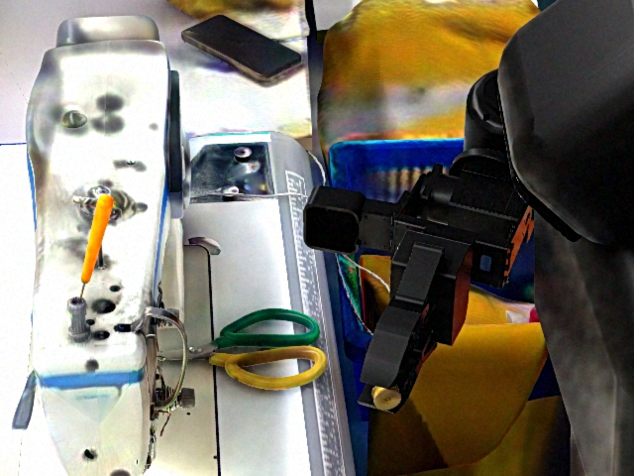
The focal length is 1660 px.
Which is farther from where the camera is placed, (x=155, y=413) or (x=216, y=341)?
(x=216, y=341)

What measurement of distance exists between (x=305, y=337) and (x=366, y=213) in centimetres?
28.3

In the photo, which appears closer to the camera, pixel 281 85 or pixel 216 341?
pixel 216 341

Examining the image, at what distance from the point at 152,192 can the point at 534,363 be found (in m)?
0.58

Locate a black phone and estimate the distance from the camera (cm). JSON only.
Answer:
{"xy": [261, 50], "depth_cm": 208.4}

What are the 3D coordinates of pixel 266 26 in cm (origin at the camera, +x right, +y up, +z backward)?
(-6.5, 27.3, -214.1)

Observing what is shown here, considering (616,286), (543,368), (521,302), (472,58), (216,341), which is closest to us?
(616,286)

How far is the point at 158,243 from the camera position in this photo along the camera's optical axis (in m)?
1.42

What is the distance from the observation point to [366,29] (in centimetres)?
257.7

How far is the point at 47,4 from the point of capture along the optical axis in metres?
2.20

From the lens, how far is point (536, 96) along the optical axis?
0.98 m

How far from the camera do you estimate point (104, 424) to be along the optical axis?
1.31 m

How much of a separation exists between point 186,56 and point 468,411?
584mm

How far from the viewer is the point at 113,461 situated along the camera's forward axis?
133.4 cm

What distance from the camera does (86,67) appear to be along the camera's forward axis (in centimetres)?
161.3

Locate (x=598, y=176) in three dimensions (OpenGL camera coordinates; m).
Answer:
(0.164, 0.036, -0.965)

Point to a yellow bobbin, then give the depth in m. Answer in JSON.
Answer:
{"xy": [388, 400], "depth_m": 1.229}

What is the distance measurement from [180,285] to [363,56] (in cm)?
91.4

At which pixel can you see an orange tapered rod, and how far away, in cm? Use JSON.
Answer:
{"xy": [105, 199], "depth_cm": 121.7}

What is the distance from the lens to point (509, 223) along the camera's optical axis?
4.509 feet

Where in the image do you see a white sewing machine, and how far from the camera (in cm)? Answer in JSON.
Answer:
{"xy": [94, 142], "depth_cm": 150.9}

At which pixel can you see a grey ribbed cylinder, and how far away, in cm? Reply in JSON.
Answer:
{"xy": [79, 324], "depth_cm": 127.7}
